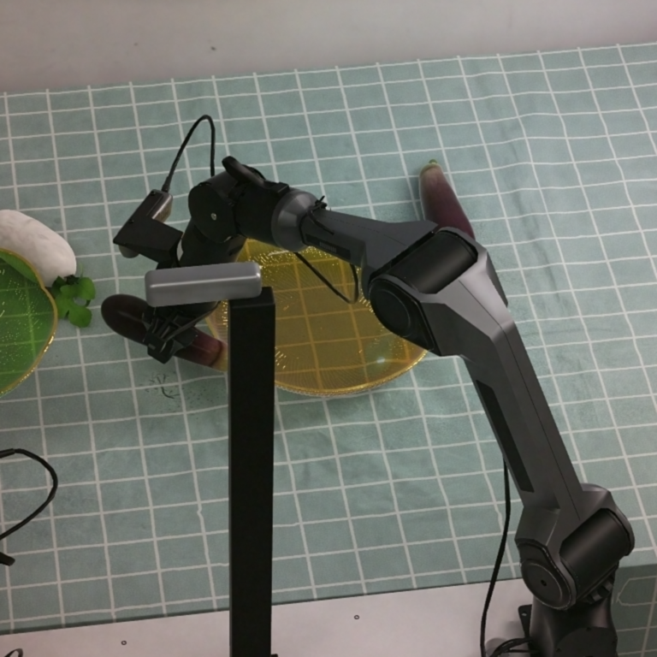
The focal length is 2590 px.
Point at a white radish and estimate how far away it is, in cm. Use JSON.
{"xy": [49, 259], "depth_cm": 269.8}
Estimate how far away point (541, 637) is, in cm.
237.7
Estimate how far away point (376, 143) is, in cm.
290.3
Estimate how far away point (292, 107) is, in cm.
294.1
